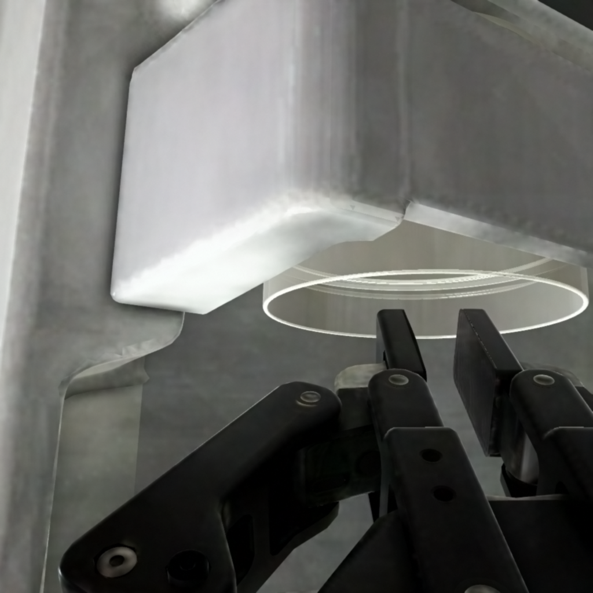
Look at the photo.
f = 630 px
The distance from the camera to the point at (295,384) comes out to 0.124m.
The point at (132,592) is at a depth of 0.078m.
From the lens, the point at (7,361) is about 0.125m away.
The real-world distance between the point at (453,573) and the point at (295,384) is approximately 0.055m.
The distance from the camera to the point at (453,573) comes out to 0.074m.
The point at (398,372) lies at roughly 0.127m from the camera.
